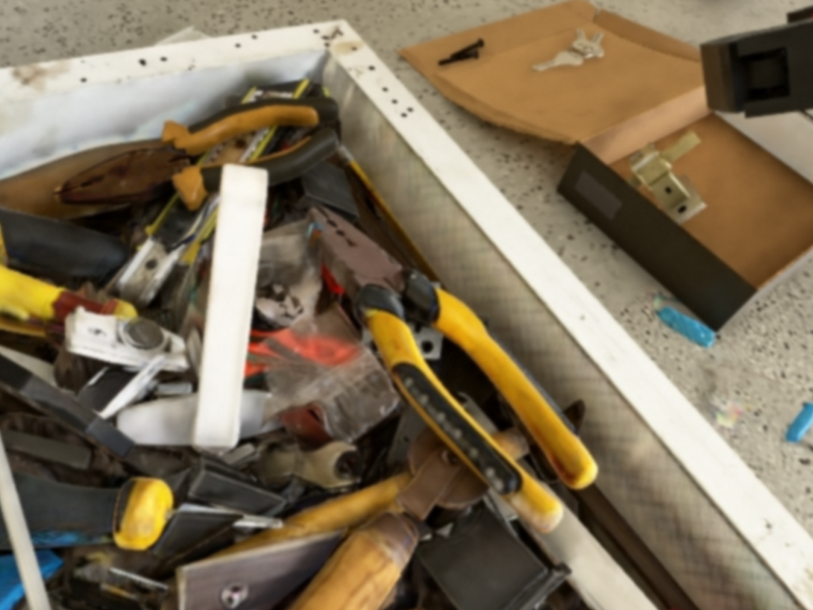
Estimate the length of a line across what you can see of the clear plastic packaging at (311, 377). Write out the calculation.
True size ≈ 5.2 cm
Opposite edges: (263, 405), (367, 346)
Size in pixels = √((367 - 263)² + (405 - 346)²) = 120 px
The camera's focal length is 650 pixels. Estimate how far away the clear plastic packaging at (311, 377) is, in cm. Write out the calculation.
Depth = focal length · true size / size in pixels = 650 · 5.2 / 120 = 28.2 cm
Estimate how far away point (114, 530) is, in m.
0.209
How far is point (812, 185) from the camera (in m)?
0.503
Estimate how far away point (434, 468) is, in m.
0.231
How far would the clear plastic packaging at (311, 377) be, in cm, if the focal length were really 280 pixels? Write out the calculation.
Depth = focal length · true size / size in pixels = 280 · 5.2 / 120 = 12.1 cm
